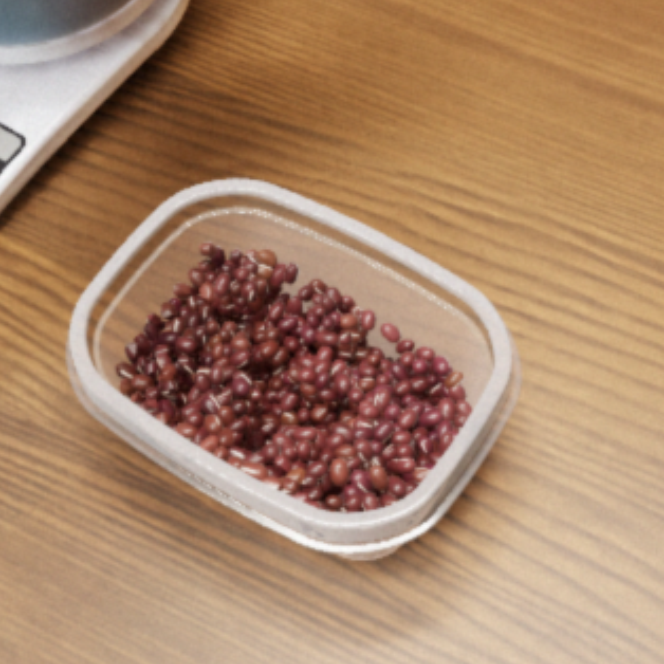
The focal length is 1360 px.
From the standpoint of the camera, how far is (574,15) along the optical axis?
676mm

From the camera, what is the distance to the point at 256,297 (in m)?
0.558

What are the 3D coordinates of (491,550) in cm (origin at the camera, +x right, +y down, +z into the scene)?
(6.2, 8.5, 53.4)

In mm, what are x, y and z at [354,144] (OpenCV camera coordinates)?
(11, -89, 642)

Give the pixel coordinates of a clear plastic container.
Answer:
(421,318)

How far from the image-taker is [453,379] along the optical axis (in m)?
0.526

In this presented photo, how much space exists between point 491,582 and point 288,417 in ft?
0.332

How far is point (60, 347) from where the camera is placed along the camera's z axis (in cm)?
59.5

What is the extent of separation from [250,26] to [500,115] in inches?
5.45

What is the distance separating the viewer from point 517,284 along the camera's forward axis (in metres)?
0.596

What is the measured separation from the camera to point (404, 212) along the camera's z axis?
620 millimetres

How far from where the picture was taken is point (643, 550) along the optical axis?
0.530m

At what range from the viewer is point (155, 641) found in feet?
1.718

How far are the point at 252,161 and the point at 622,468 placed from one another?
0.225m

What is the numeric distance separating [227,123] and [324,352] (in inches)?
6.57

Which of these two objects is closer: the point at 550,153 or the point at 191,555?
the point at 191,555

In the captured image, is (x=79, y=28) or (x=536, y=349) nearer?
(x=536, y=349)
